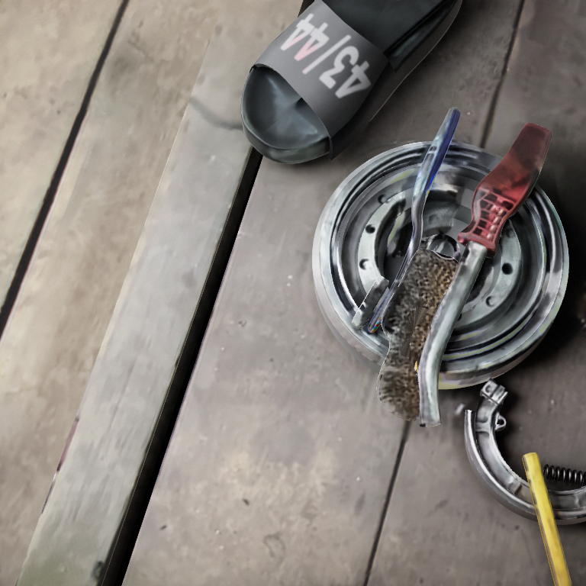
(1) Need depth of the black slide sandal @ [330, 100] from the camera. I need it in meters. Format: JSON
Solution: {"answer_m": 1.012}
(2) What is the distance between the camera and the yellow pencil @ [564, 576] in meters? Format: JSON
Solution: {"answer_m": 0.914}
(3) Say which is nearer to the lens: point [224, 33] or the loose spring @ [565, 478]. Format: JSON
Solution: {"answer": "loose spring @ [565, 478]"}
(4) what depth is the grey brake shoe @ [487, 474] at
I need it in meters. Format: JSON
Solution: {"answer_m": 0.937}
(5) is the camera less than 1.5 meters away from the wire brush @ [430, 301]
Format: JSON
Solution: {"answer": true}
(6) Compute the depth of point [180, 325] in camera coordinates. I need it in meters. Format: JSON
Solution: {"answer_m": 1.018}
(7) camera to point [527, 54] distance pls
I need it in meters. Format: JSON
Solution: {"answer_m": 1.073}
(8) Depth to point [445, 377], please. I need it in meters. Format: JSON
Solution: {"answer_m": 0.957}
